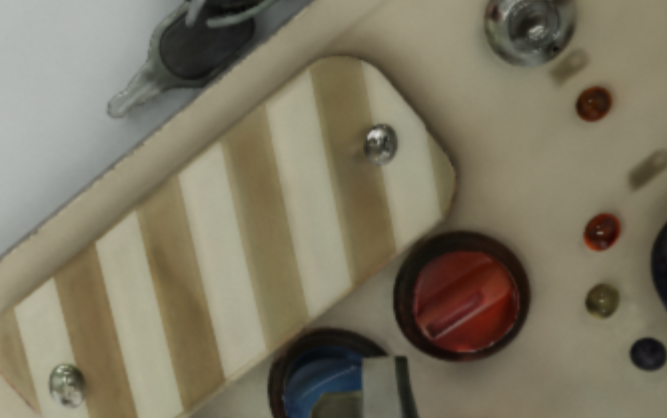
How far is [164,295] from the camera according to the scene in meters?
0.183

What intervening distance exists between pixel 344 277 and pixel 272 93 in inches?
1.27

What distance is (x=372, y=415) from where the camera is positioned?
0.140 metres

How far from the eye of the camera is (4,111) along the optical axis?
0.213m

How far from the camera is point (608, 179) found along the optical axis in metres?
0.180

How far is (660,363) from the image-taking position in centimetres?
18.6

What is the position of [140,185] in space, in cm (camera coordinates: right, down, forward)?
(-3.2, -0.4, 18.3)

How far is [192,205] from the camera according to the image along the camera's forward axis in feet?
0.586

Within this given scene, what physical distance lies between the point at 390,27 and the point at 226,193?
1.48 inches

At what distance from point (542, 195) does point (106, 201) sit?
0.238 feet

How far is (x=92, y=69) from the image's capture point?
8.26 inches

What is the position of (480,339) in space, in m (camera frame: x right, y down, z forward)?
(0.024, 0.021, 0.182)

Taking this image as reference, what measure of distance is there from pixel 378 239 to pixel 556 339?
36 mm

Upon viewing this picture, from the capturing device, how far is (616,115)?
6.96 inches

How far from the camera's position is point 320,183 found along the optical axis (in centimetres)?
17.7

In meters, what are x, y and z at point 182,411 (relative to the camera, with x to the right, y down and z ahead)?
(-0.026, 0.034, 0.189)
